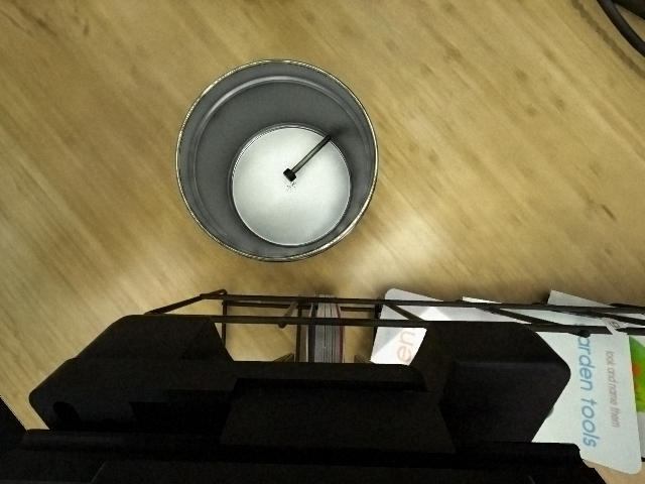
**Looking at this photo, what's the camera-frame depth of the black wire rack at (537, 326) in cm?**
11.2

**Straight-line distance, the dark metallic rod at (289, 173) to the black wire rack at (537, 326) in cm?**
16.8

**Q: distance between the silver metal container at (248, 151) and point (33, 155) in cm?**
20.5

